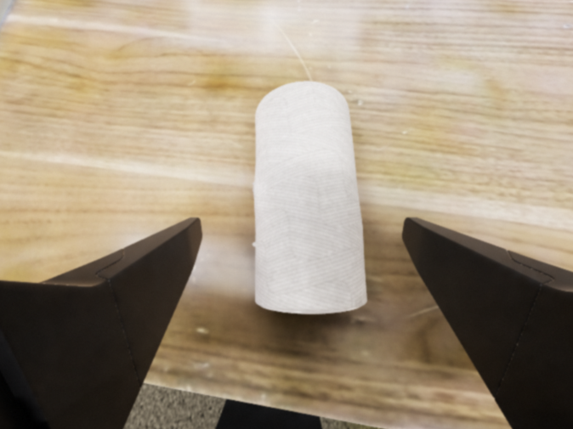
the white string spool at pixel (324, 211) to the point at (148, 279) dist	6.4 cm.
the point at (8, 38) depth	15.9 cm.
the white string spool at pixel (324, 211) camera range	10.0 cm.
front-most of the point at (148, 279), the point at (533, 162)	The point at (148, 279).
